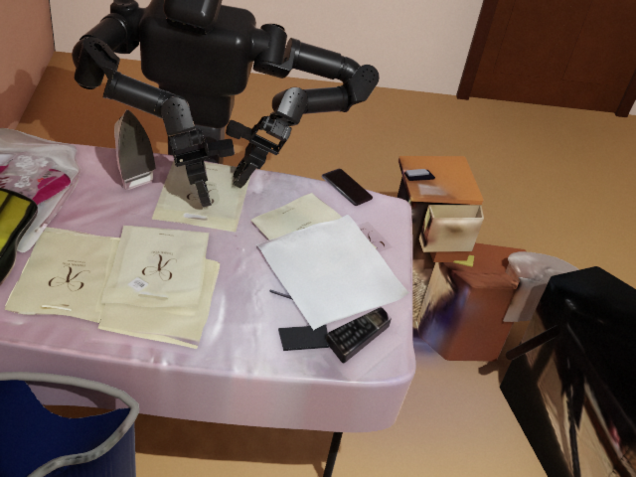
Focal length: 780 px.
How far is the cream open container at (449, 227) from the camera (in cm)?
272.3
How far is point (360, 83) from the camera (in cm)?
238.9
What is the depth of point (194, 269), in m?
2.18
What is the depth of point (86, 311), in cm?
203.5
